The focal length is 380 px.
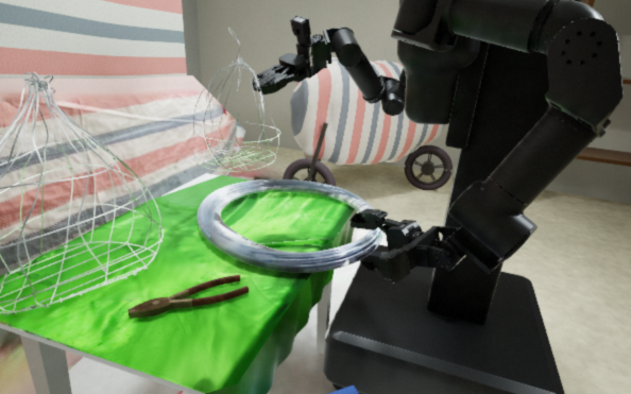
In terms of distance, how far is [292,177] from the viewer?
2.250 meters

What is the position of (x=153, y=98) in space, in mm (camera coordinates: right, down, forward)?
(-585, -357, 1378)

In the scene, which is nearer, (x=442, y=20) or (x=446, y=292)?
(x=442, y=20)

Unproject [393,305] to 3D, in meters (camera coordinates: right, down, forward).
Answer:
(0.234, 0.325, 1.117)

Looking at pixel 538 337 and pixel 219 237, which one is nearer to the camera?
pixel 219 237

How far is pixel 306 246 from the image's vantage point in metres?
0.824

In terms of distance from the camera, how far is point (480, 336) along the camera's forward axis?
1014 mm

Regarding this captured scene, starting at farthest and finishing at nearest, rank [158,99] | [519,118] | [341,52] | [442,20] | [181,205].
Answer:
[158,99] → [341,52] → [181,205] → [519,118] → [442,20]

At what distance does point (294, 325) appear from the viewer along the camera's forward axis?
70.0 cm

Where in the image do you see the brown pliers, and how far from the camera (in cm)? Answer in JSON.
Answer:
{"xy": [154, 308], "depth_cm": 59.2}

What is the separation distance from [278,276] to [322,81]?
1515 mm

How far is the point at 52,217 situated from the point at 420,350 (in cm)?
105.7

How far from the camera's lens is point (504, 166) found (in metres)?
0.574

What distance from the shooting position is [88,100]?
1.116 metres

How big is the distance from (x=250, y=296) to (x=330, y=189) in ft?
1.607

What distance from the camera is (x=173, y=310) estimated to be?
2.007 feet

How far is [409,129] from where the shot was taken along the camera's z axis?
7.841 feet

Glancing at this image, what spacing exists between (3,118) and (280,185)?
672 millimetres
